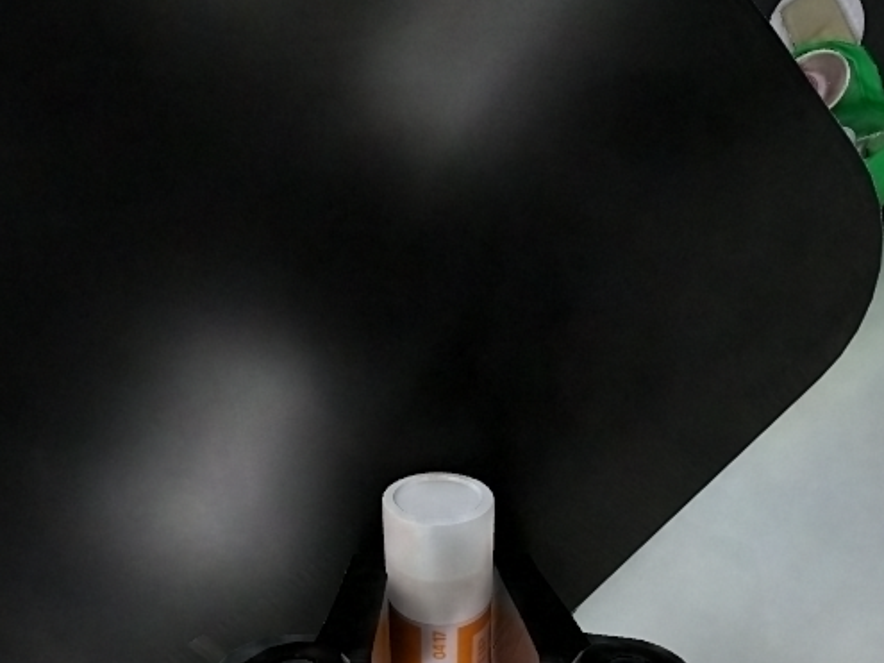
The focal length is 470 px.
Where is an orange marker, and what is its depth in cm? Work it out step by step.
Pixel: (449, 647)
Edge pixels: (389, 639), (491, 639)
Size in pixels = 491 - 389 = 102 px
Actual size ~ 1.7 cm
Depth = focal length * actual size / size in pixels = 470 * 1.7 / 102 = 7.8 cm
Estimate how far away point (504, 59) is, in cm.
7.4
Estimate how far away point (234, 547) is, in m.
0.091
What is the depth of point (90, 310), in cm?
8.1
